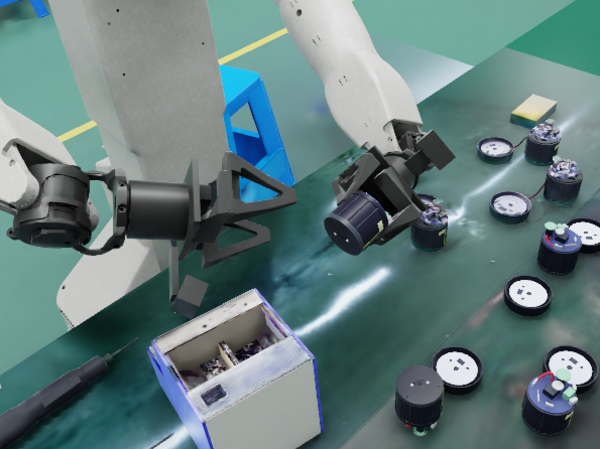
Could you estimate how far the small cream box near (537, 113) is from the camera?
=> around 1259 millimetres
The small cream box near (537, 113) and the black electric screwdriver near (13, 418): distance?
=> around 1040 millimetres
How far off is the spot at (399, 257) from the spot at (131, 140)?
=> around 453 millimetres
What's the z-distance of the spot at (547, 100) from the camera?
=> around 1293 millimetres
Taking 1000 millimetres as the threshold, is the black electric screwdriver near (13, 418) beyond it from the camera?
=> no
